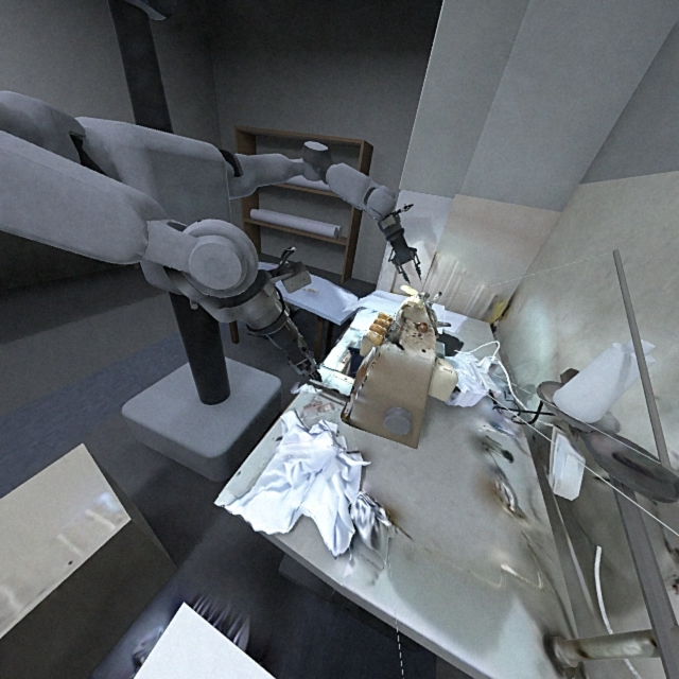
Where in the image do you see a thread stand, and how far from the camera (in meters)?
(637, 471), 0.264 meters

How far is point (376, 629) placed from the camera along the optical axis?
71.1 cm

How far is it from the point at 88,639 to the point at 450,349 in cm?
122.0

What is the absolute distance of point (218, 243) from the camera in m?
0.254

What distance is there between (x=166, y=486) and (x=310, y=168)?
1.410 metres

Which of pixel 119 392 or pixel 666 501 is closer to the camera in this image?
pixel 666 501

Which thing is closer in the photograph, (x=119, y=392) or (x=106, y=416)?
(x=106, y=416)

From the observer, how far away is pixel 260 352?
1743mm

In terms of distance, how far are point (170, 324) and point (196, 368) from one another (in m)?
1.306

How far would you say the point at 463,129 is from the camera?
0.921 meters

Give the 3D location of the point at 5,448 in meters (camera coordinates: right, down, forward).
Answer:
(-1.437, 0.468, 0.992)

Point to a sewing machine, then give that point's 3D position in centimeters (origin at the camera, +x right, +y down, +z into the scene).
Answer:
(403,389), at (12.1, 9.5, 43.3)

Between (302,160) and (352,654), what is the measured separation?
1.638 meters

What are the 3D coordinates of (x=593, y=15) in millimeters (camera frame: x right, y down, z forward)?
(764, -974, 692)

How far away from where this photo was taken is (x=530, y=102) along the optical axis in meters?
0.821

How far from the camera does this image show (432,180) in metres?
1.020

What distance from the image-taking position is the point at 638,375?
0.289 meters

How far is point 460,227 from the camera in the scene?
3.472 ft

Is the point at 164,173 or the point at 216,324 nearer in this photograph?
the point at 164,173
